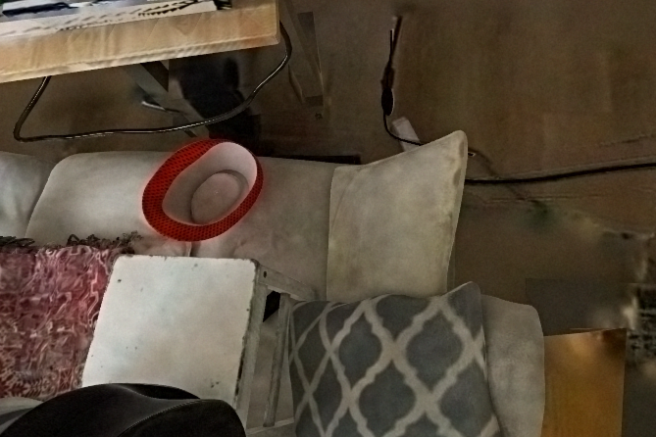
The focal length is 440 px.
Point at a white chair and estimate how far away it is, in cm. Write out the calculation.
Pixel: (203, 309)
Edge pixels: (99, 314), (282, 365)
Size in pixels = sqrt((282 - 99)^2 + (365 - 314)^2) = 190 px
True size: about 31.1 cm
Distance = focal length * true size / size in pixels = 440 * 31.1 / 190 = 72.0 cm
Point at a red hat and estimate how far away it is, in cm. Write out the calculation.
Pixel: (170, 209)
Edge pixels: (159, 233), (246, 147)
Size in pixels = sqrt((246 - 159)^2 + (233 - 147)^2) = 122 px
True size: about 25.5 cm
Distance = focal length * true size / size in pixels = 440 * 25.5 / 122 = 92.0 cm
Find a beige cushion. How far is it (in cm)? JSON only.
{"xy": [399, 216], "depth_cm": 75.6}
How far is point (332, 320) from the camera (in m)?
0.74
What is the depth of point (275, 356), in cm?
79.0
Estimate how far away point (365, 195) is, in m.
0.82
